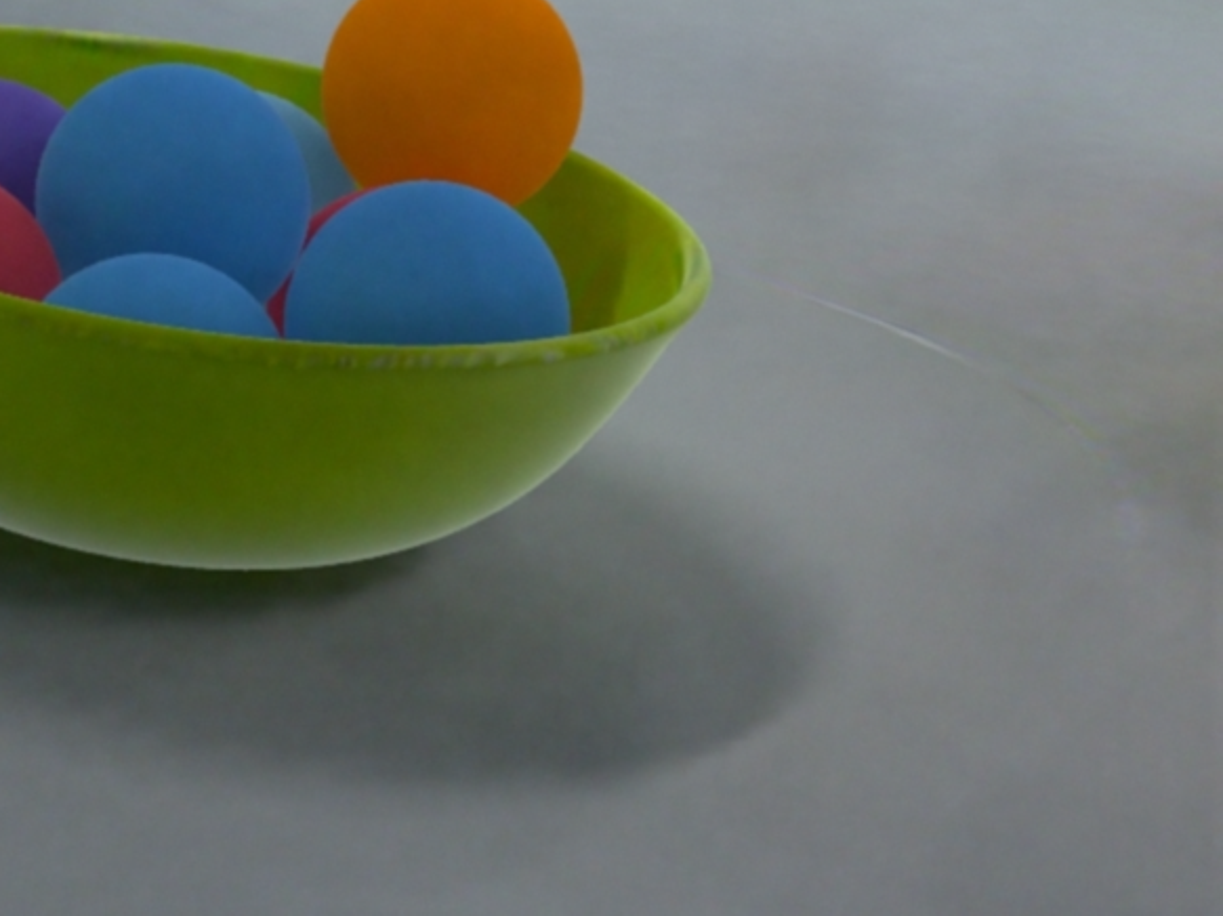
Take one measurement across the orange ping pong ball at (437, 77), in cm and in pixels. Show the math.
True size ≈ 3.9 cm
Edge pixels: (323, 62), (581, 96)
Size in pixels = sqrt((581 - 323)^2 + (96 - 62)^2) = 260 px
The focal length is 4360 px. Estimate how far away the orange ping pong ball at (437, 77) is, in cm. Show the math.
Distance from the camera = focal length * true size / size in pixels = 4360 * 3.9 / 260 = 65.4 cm
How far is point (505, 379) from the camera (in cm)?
57.4
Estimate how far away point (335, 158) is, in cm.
65.9
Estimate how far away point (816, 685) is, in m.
0.62
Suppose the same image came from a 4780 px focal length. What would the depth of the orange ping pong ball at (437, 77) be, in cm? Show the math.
Distance from the camera = focal length * true size / size in pixels = 4780 * 3.9 / 260 = 71.7 cm
